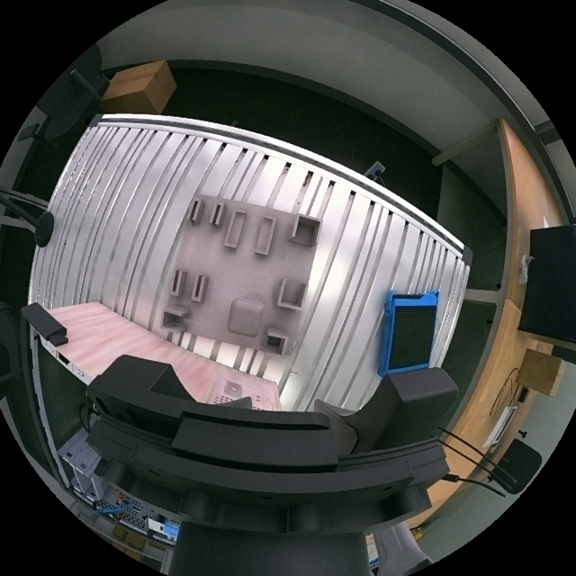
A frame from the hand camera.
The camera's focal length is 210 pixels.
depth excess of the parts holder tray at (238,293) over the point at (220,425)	28 centimeters
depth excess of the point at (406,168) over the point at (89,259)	91 centimeters
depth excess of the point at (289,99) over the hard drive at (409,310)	75 centimeters
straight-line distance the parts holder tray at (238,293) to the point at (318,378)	19 centimeters
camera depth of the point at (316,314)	33 centimeters
